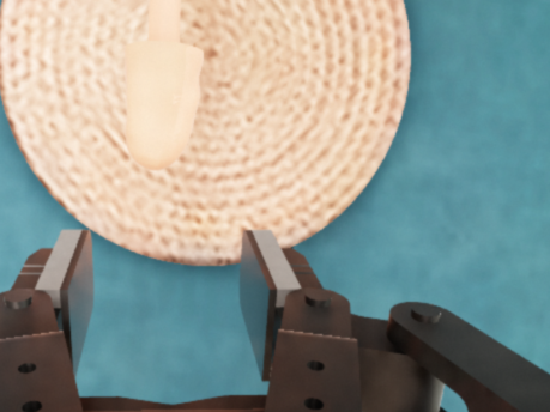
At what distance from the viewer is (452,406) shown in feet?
0.876

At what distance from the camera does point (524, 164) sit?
0.274m

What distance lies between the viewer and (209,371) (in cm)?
24.7

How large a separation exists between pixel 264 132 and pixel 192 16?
0.173 ft

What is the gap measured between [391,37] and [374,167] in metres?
0.051

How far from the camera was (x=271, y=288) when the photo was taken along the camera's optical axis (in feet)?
0.402

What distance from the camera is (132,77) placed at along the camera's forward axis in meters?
0.147

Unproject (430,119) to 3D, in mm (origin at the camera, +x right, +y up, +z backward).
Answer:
(62, 34, -266)

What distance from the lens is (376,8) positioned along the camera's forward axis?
25.6 centimetres

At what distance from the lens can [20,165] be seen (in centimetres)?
23.4

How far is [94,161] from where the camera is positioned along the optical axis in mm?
233

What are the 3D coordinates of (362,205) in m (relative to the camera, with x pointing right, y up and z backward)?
(0.034, -0.001, -0.260)

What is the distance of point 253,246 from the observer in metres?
0.143

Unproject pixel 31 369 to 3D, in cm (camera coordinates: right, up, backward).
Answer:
(-3.4, -2.3, -8.0)
